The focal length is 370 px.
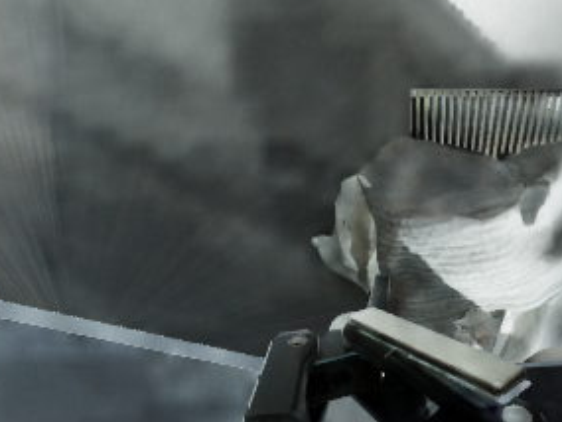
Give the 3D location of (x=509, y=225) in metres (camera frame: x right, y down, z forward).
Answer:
(0.092, 0.005, 0.131)

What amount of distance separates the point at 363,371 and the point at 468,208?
7.5 centimetres

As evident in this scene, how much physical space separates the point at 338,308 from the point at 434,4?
19.9cm

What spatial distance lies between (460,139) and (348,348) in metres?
0.117

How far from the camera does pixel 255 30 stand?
0.185 metres

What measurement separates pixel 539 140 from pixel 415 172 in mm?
70

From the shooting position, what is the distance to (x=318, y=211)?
230 mm

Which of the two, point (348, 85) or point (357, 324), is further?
point (348, 85)

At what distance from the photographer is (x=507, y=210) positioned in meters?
0.129

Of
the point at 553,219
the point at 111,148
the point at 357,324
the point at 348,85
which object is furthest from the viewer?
the point at 111,148

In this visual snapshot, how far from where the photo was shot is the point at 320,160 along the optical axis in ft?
0.690

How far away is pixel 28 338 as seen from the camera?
223 mm

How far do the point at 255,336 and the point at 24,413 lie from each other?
13.4 centimetres

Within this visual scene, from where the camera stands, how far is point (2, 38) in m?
0.222

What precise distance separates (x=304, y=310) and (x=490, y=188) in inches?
7.11

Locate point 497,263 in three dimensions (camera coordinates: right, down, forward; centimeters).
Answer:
(9.0, 2.1, 13.6)

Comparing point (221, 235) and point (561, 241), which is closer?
point (561, 241)

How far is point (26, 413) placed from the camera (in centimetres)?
27.8

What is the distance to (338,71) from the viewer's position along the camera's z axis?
0.183 metres

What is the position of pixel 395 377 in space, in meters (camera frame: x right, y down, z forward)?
(0.029, 0.043, 0.088)

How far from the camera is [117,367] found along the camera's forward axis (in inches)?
8.94

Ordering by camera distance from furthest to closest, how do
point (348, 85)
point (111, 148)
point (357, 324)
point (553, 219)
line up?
point (111, 148)
point (348, 85)
point (553, 219)
point (357, 324)
